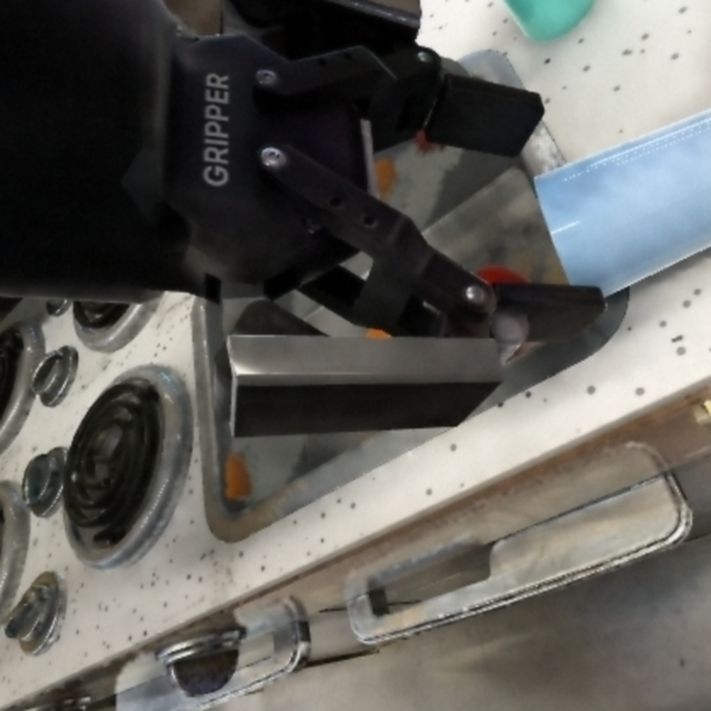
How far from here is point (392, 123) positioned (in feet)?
0.592

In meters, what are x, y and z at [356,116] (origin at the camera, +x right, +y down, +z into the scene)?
(0.002, -0.066, 0.156)

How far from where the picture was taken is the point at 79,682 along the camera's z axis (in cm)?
39.2

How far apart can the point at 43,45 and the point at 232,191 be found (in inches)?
1.59

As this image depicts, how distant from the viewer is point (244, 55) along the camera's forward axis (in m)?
0.155

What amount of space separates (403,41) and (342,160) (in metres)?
0.066

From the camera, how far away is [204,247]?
0.126 m

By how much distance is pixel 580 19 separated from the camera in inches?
9.67

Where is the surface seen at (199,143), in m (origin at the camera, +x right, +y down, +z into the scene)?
(-0.034, -0.049, 0.138)

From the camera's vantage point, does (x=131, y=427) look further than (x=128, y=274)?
Yes

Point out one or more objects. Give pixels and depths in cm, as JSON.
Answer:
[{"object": "stove knob", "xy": [34, 597], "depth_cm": 39.1}, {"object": "blue cup", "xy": [699, 193], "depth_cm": 15.2}]

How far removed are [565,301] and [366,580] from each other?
0.234 meters

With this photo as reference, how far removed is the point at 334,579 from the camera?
0.294 m

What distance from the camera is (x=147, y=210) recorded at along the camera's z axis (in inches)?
4.77

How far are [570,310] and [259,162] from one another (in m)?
0.088

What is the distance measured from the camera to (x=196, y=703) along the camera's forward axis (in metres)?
0.470
